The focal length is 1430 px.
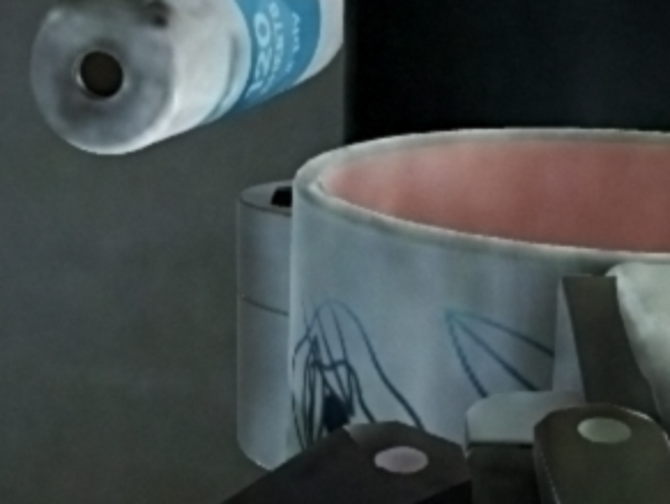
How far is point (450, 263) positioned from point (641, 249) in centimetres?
9.9

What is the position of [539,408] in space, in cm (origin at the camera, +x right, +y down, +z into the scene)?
(2.0, 1.5, 14.1)

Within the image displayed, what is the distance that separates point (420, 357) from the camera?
18.3 cm

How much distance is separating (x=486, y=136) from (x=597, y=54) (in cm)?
25.2

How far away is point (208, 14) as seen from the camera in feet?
3.553

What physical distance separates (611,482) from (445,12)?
385mm

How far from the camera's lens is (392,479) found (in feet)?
0.386

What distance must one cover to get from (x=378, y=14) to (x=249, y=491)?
0.402 metres

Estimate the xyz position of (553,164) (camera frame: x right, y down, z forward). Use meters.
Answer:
(0.041, -0.016, 0.264)

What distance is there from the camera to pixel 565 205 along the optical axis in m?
0.267

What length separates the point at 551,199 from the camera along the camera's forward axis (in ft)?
0.873

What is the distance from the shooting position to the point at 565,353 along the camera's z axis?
158mm

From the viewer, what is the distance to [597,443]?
124 millimetres

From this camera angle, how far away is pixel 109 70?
106.4cm

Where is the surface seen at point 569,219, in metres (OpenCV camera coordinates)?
(0.044, -0.006, 0.267)

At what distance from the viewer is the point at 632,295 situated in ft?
0.514

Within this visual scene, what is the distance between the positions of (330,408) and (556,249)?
0.146ft
